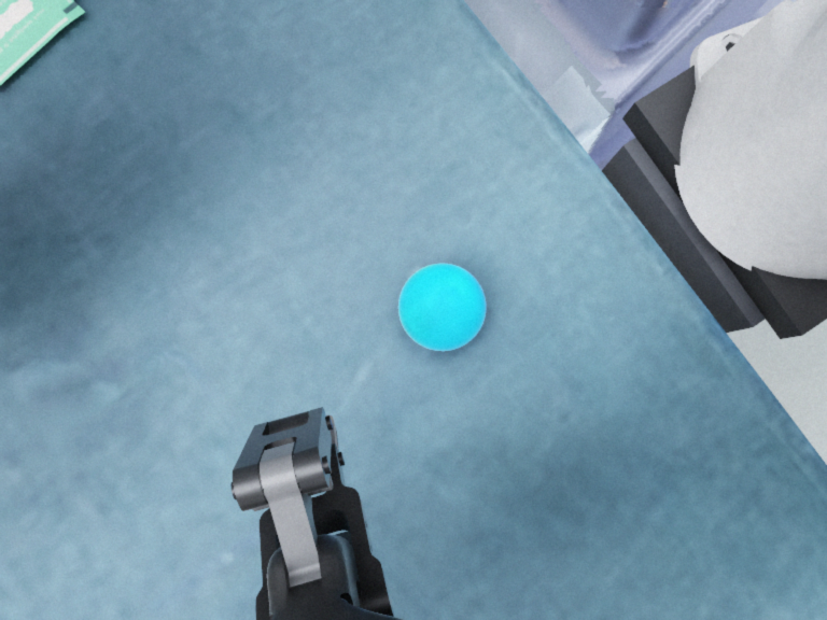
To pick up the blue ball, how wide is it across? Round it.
0.05 m or so.
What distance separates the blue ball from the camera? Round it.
The blue ball sits about 0.37 m away.
